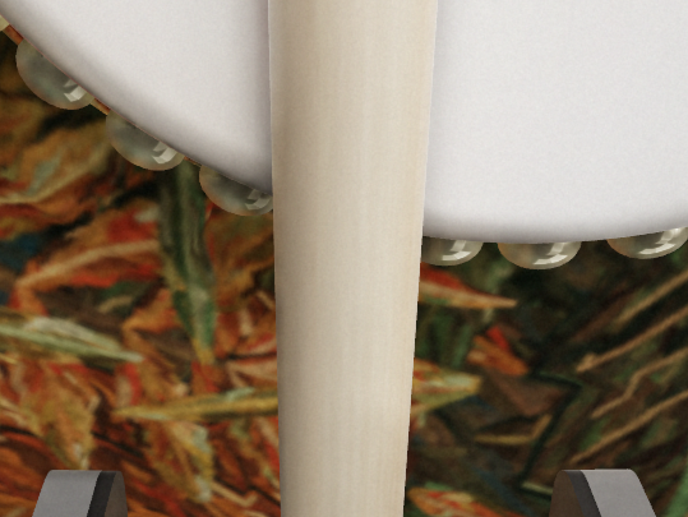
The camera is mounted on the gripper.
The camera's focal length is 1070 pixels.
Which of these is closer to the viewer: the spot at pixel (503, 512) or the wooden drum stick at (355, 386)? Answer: The wooden drum stick at (355, 386).
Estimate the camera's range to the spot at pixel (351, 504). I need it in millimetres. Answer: 122 millimetres from the camera.
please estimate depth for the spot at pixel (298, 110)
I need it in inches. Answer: About 4.0 inches.
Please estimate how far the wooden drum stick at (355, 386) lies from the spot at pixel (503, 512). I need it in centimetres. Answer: They're about 19.1 centimetres apart.
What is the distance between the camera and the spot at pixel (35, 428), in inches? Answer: Somewhere near 10.7 inches.
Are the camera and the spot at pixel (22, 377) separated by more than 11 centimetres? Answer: yes
